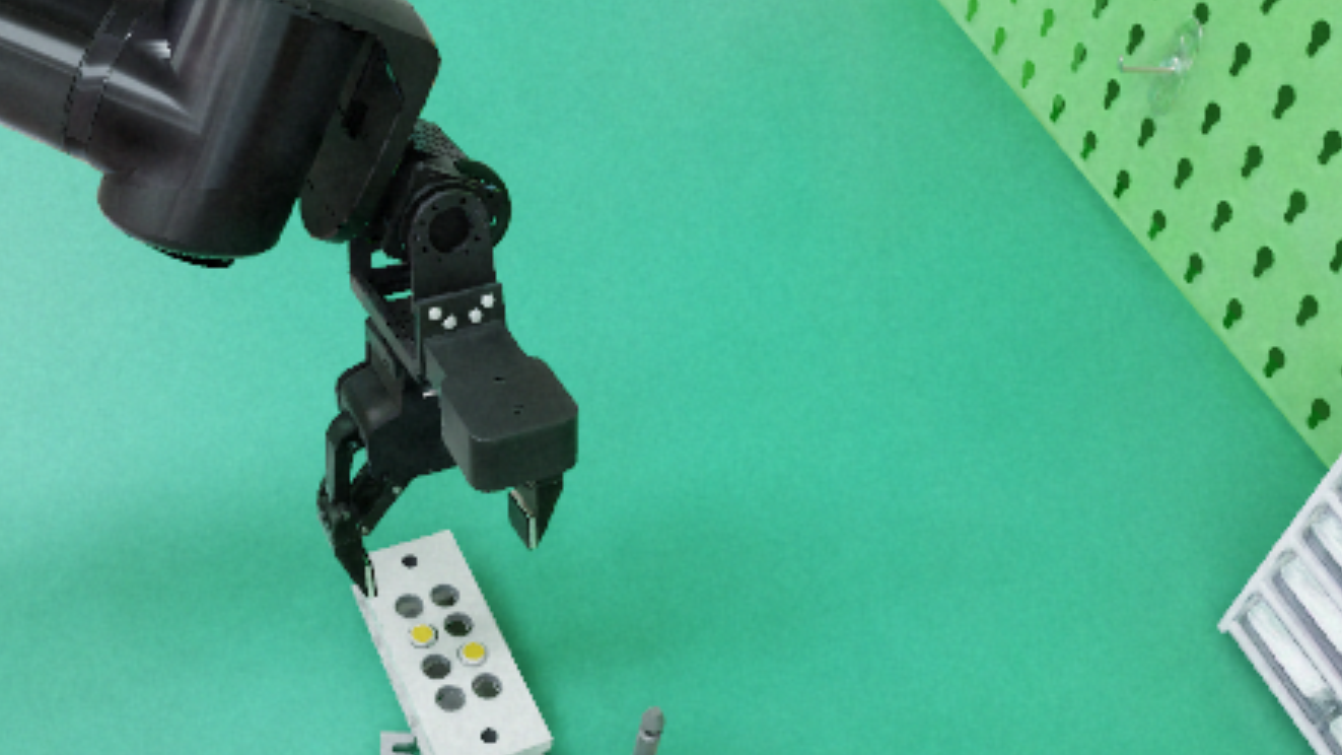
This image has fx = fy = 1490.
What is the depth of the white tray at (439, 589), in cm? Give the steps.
Real span ≈ 6.8 cm
Opposite edges: (392, 689), (504, 641)
Span in the image = √((504 − 392)² + (689 − 641)²) = 122 px
Depth = focal length × real span ÷ span in the image = 1490 × 6.8 ÷ 122 = 83.0 cm
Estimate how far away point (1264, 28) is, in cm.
101.0
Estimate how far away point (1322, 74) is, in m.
0.969
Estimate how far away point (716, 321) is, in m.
1.060
